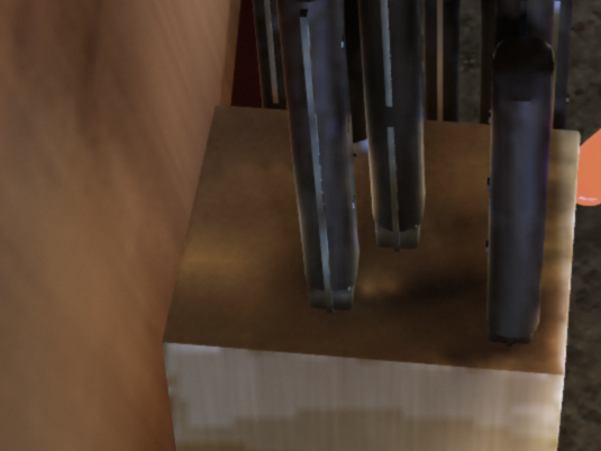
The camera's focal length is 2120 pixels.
Prompt: depth of pixel column 303, row 427
Roughly is fine.
Response: 0.59 m

Prompt: How much distance separates the camera from pixel column 215, row 450? Roughly is fine.
Response: 0.60 m

Prompt: need distance pixel column 215, row 450 to pixel column 411, row 44
Roughly is fine.
Response: 0.15 m

Prompt: Would pixel column 411, row 44 be more than 1 m from the camera in this shot? Yes or no?
Response: no

Prompt: How far does the camera sit from pixel column 299, row 414? Roughly is fine.
Response: 0.59 m

Prompt: What's the depth to pixel column 264, row 50? Roughly is fine.
Response: 0.62 m

Prompt: Quick check: how far is pixel column 264, row 50 from pixel column 303, row 427? Roughly is fine.
Response: 0.11 m

Prompt: distance camera pixel column 270, row 314
Roughly is fine.
Response: 0.57 m

